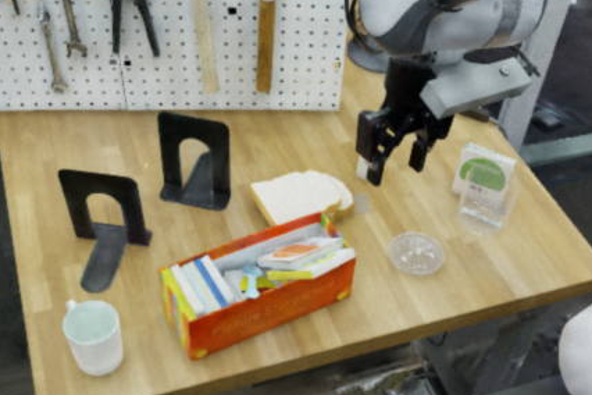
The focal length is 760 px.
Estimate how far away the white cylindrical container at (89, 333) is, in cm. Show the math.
Actual span ~ 10.4 cm
Opposite edges: (92, 300), (92, 375)
Span in pixels = 375 - 300 = 75 px
Distance = focal length * actual span / span in pixels = 760 * 10.4 / 75 = 105.4 cm
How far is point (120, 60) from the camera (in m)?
1.350
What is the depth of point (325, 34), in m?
1.368
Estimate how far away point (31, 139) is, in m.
1.367
